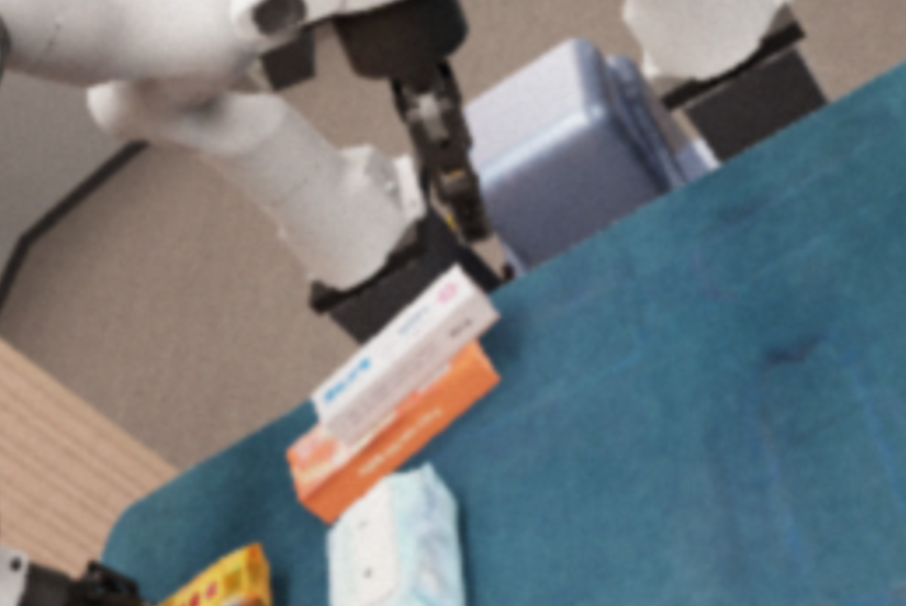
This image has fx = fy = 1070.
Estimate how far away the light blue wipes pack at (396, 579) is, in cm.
88.5
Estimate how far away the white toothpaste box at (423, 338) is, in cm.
100.3
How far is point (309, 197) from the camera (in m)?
1.22
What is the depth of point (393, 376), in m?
1.00
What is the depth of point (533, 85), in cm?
124.7
